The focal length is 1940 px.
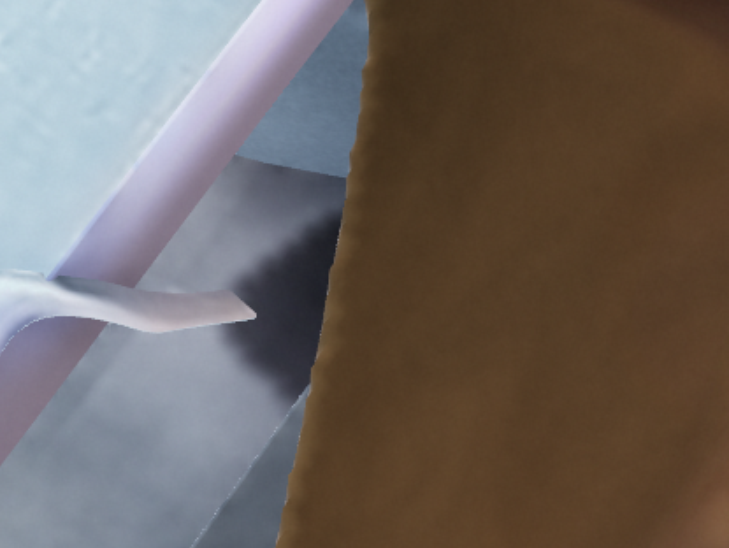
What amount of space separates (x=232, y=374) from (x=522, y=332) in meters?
0.62

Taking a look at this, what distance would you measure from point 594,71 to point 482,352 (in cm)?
10.1

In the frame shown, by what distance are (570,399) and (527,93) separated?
10.5 cm

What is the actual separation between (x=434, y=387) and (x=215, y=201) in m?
0.68

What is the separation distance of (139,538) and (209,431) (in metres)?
0.08

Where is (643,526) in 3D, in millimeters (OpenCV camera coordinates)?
(82, 74, 570)

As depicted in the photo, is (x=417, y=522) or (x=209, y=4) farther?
(x=417, y=522)

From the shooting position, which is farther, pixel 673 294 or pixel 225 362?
pixel 225 362

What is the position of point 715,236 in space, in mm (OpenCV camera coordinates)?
(108, -12, 599)

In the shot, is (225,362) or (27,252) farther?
(225,362)

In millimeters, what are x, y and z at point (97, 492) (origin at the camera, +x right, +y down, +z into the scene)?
(-163, 133, 1180)

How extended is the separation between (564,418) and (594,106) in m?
0.10

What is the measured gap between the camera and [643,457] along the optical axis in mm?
577

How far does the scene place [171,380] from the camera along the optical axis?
120.7cm

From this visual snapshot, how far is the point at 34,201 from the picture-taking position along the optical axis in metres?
0.45

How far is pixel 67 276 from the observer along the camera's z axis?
1.450 ft

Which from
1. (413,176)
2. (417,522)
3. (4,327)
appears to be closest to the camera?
(4,327)

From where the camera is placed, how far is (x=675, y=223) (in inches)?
23.72

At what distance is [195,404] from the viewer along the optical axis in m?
1.20

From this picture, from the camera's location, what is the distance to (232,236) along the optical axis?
49.05 inches

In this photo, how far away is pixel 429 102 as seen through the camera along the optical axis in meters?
0.64

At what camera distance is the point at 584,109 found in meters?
0.62

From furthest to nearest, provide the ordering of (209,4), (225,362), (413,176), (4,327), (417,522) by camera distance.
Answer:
(225,362)
(413,176)
(417,522)
(209,4)
(4,327)
